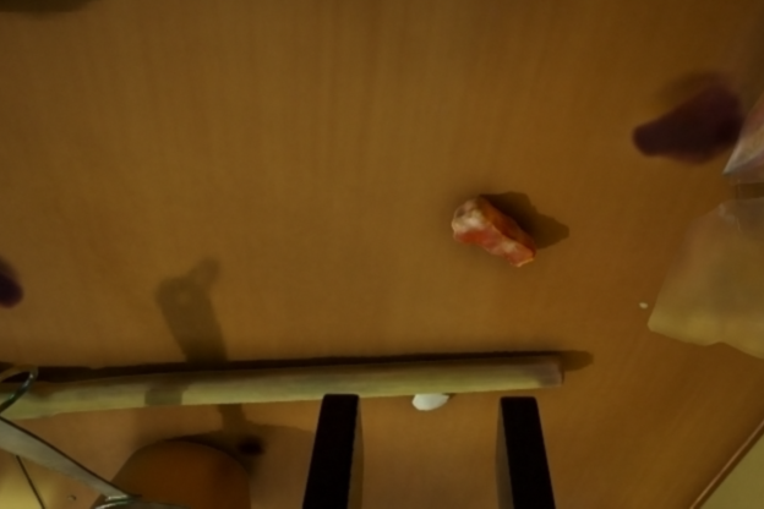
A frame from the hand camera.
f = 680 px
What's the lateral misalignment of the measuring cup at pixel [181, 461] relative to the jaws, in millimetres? left 100 mm
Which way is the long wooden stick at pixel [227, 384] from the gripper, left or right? left
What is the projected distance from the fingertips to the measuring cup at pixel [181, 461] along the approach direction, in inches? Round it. 4 in
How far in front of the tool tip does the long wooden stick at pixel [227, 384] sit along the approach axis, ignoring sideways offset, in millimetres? 83 mm
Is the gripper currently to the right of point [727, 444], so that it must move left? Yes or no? no
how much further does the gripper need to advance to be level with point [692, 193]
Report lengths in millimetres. 78 mm
